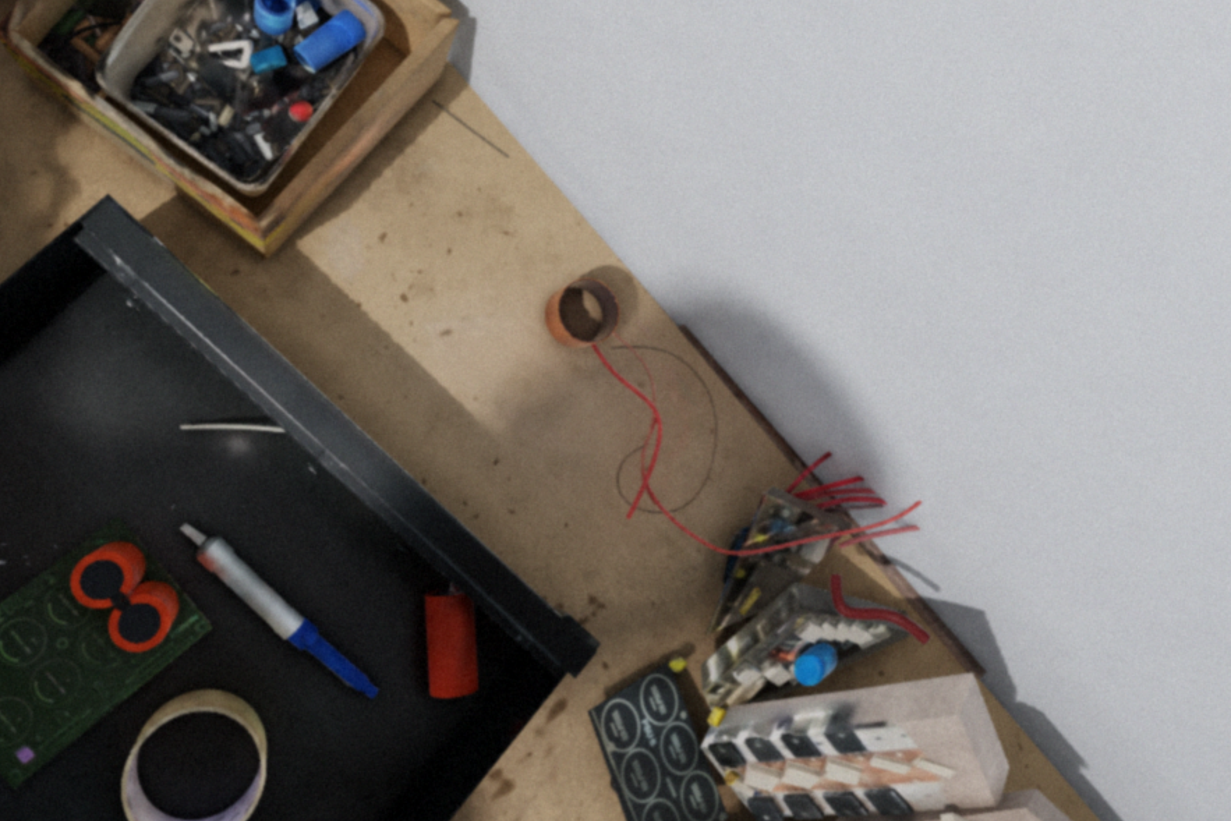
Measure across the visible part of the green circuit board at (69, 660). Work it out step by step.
True size: about 10.2 cm
Edge pixels: (14, 592), (110, 710)
Size in pixels = sqrt((110 - 14)^2 + (710 - 592)^2) = 152 px
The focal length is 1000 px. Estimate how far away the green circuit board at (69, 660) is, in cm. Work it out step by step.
Depth = focal length * true size / size in pixels = 1000 * 10.2 / 152 = 67.1 cm
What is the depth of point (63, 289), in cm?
69.7
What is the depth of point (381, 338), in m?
0.771
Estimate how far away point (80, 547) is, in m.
0.681
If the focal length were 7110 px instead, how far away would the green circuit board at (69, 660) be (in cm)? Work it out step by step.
Depth = focal length * true size / size in pixels = 7110 * 10.2 / 152 = 477.1 cm
